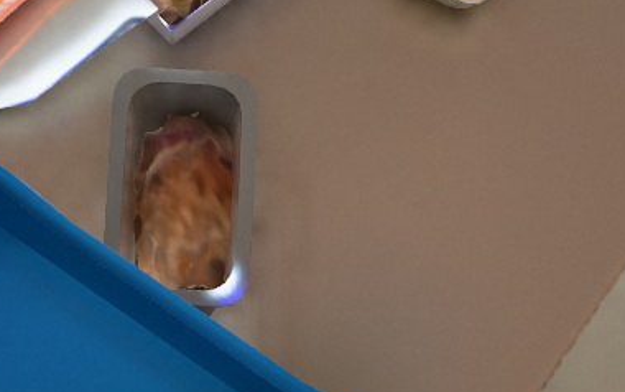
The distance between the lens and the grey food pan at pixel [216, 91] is 171 cm.
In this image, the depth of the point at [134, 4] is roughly 177 cm.
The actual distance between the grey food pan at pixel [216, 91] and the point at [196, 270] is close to 12 cm.
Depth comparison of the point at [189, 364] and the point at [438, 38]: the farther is the point at [438, 38].
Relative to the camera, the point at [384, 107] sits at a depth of 180 cm.
